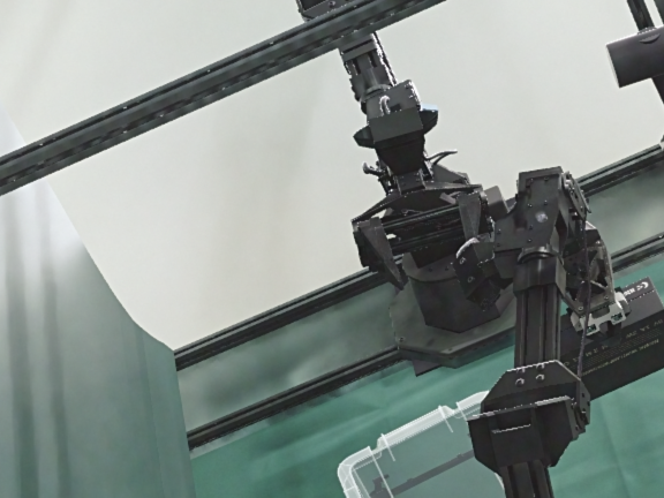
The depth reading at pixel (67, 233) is 3.5 m.
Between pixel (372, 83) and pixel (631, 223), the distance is 0.4 m.
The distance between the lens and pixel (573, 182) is 2.9 m.
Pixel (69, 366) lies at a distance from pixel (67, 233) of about 0.3 m.
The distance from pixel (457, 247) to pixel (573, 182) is 0.5 m.
